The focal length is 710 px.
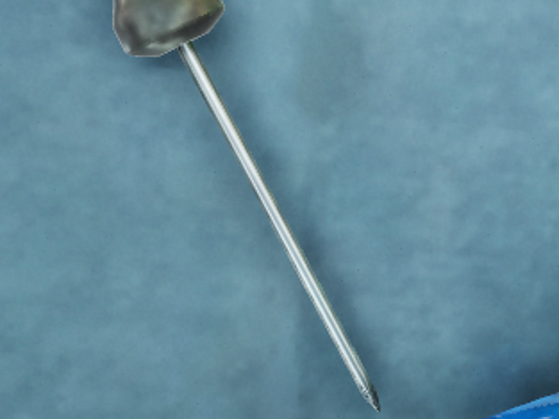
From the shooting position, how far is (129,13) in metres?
0.141

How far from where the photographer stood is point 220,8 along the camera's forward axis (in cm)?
14.7

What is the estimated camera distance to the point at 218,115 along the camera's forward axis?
154 mm

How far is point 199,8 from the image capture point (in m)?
0.142

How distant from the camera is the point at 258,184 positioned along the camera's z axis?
0.158 meters

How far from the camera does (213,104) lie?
0.154 metres

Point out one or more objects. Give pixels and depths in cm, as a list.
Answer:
- green handled screwdriver [163, 13]: 14.0 cm
